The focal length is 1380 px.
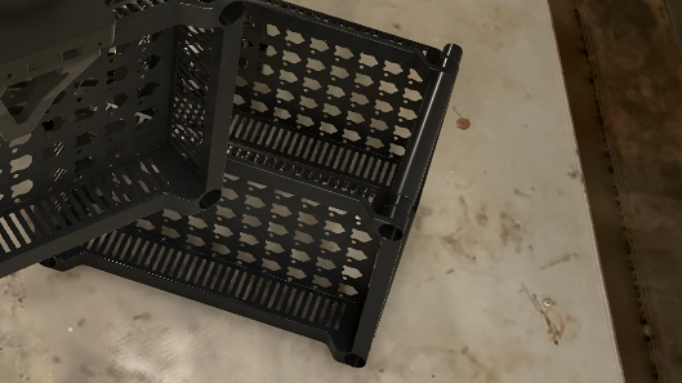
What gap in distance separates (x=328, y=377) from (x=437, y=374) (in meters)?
0.082

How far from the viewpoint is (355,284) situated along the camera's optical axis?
39.72 inches

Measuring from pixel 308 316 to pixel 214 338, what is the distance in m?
0.071

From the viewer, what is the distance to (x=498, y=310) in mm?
1064

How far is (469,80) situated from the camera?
122.7 cm

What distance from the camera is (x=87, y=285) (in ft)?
3.353

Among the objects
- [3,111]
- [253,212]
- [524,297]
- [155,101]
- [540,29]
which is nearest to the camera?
[3,111]

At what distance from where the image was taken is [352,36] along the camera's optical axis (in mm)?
1000

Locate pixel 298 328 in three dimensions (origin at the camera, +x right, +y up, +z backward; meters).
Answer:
(-0.031, -0.100, -1.013)

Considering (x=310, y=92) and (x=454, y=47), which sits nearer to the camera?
(x=454, y=47)

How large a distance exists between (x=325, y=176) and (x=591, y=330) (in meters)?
0.273

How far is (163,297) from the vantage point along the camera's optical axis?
1025 millimetres

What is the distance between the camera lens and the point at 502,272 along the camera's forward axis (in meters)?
1.089

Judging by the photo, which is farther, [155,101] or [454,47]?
[454,47]

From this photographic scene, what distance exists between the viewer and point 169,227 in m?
1.022

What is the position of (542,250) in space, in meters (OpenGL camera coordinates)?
(0.162, -0.048, -1.110)

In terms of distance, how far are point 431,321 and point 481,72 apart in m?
0.285
